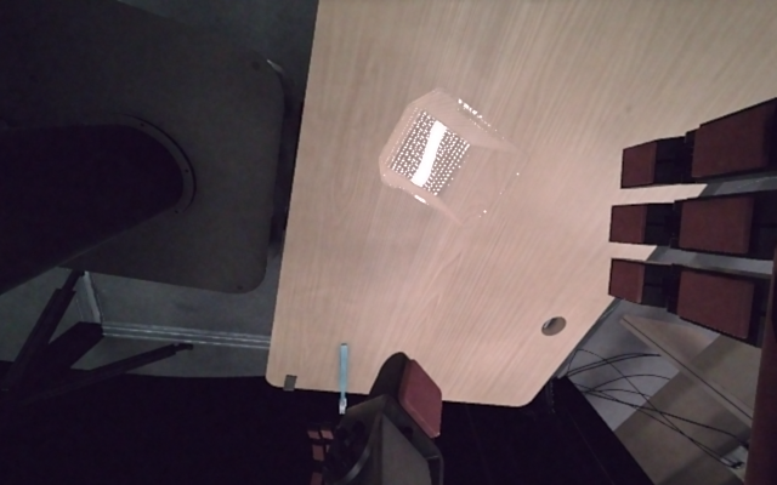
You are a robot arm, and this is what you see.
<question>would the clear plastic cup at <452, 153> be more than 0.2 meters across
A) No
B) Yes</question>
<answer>A</answer>
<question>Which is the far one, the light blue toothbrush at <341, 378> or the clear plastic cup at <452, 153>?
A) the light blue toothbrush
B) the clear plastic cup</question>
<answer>A</answer>
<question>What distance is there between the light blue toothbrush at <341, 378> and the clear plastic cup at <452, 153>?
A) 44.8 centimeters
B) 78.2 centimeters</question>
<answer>A</answer>
